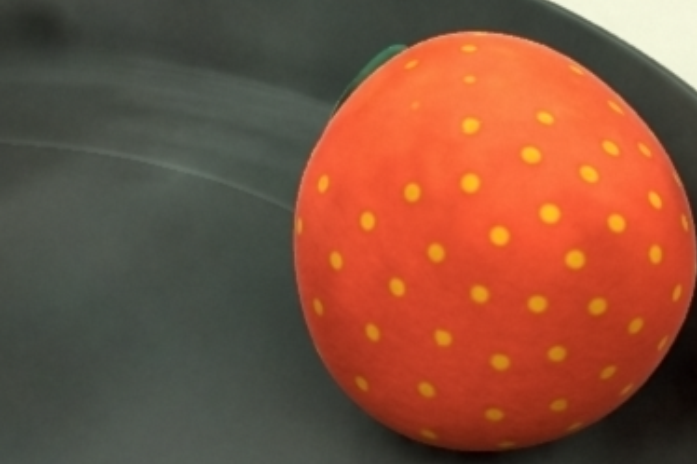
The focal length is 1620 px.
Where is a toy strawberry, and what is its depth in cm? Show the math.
Pixel: (442, 187)
Opposite edges: (399, 434), (582, 67)
Span in the image = √((582 - 399)² + (434 - 67)²) = 410 px
Physical span ≈ 4.9 cm
Distance from the camera = focal length × physical span / span in the image = 1620 × 4.9 / 410 = 19.4 cm
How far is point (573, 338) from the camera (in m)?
0.179
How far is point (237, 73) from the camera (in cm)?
28.2
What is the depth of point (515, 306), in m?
0.178
